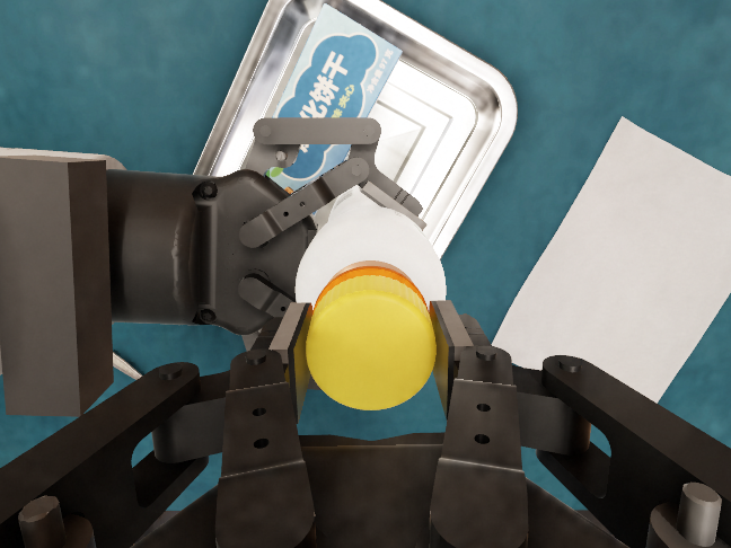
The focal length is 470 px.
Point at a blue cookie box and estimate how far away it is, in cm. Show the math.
Location: (350, 84)
Edge pixels: (298, 59), (378, 96)
Apparent size = √((378 − 298)² + (96 − 59)²) = 88 px
Real size ≈ 5.5 cm
Depth = focal length × real size ÷ apparent size = 470 × 5.5 ÷ 88 = 29.4 cm
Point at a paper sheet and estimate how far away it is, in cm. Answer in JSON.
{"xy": [642, 265], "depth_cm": 37.5}
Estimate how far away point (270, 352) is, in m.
0.117
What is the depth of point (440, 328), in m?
0.134
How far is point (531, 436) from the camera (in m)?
0.108
